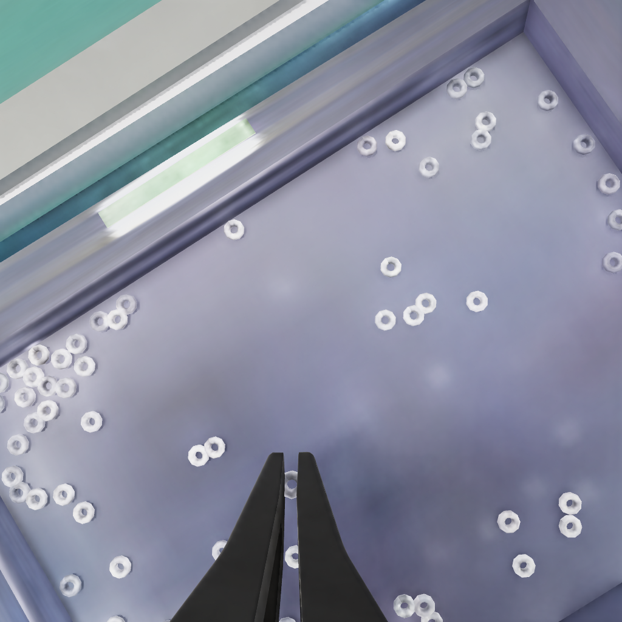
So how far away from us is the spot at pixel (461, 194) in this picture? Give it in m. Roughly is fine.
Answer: 0.16 m
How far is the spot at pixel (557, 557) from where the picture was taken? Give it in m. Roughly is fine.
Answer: 0.15 m
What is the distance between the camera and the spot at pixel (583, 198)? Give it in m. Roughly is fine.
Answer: 0.16 m
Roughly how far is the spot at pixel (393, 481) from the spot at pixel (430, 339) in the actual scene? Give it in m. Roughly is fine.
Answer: 0.05 m
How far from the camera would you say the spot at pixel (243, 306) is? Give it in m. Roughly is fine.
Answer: 0.16 m
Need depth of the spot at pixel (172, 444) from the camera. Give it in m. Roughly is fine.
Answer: 0.16 m
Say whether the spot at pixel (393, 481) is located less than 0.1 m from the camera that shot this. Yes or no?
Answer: no
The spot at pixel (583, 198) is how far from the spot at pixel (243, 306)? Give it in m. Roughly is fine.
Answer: 0.11 m
